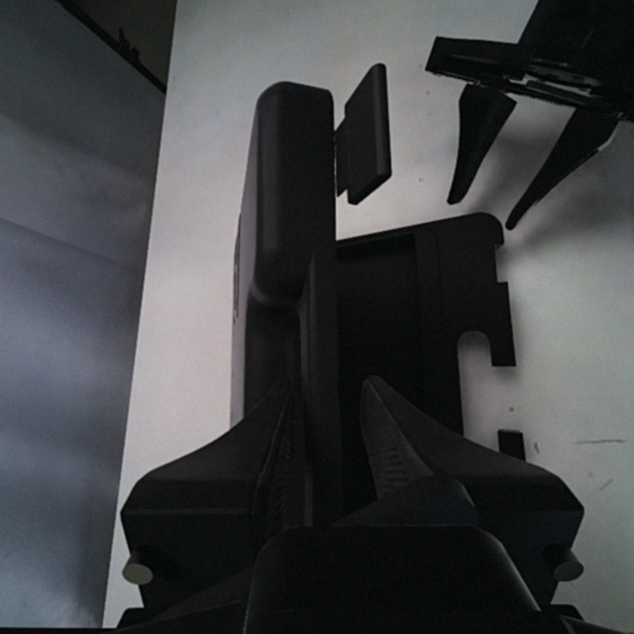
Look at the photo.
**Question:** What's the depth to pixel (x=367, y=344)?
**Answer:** ~11.2 inches

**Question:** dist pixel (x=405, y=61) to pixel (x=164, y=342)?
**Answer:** ~16.8 inches

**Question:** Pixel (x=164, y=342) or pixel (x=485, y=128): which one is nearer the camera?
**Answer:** pixel (x=485, y=128)

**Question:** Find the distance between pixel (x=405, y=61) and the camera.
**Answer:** ~12.1 inches

